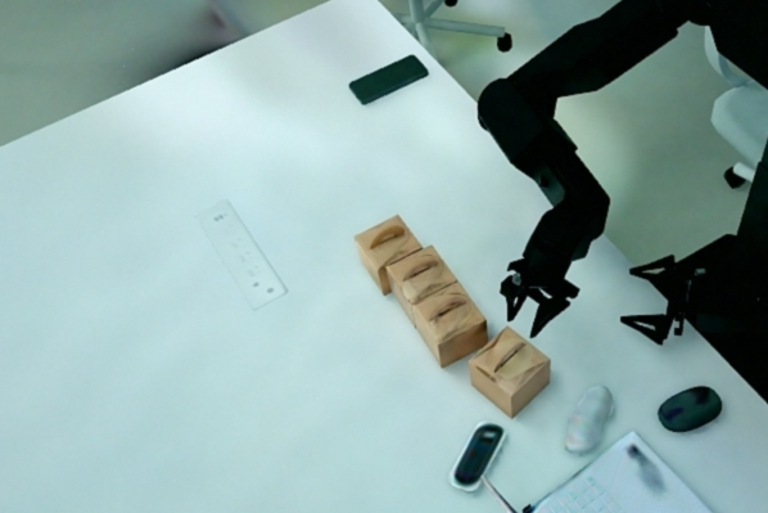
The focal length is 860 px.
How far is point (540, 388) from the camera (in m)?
1.461
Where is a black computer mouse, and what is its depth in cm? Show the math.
Location: (703, 408)
Edge pixels: (661, 424), (719, 395)
Size in pixels = √((719 - 661)² + (424 - 395)²) = 65 px
Real size ≈ 10.4 cm
Distance = focal length × real size / size in pixels = 860 × 10.4 / 65 = 137.6 cm
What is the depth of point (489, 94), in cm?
144.9
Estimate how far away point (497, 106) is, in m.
1.429
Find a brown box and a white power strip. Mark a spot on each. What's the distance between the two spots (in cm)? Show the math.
Brown box: at (455, 337), depth ≈ 146.3 cm
White power strip: at (254, 286), depth ≈ 167.1 cm
Offset across the image ≈ 38.9 cm
Depth offset = 167.1 - 146.3 = 20.8 cm
Straight-line distance = √(offset across the image² + depth offset²) = √(38.9² + 20.8²) = 44.1 cm
